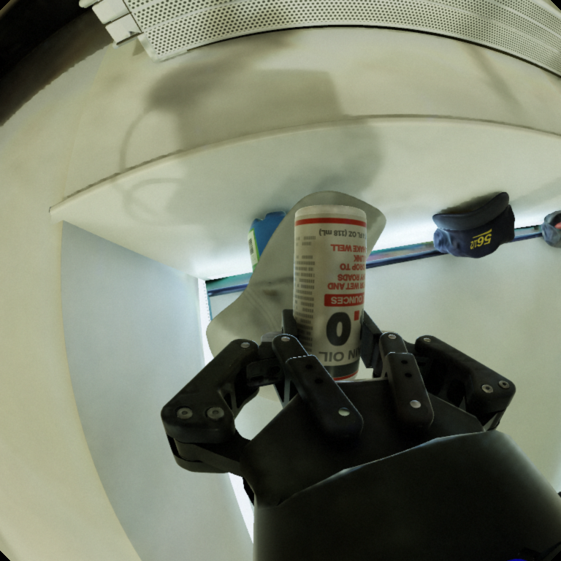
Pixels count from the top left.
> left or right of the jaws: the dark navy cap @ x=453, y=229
Right.
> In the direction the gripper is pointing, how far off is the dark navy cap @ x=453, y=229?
Approx. 27.3 cm.
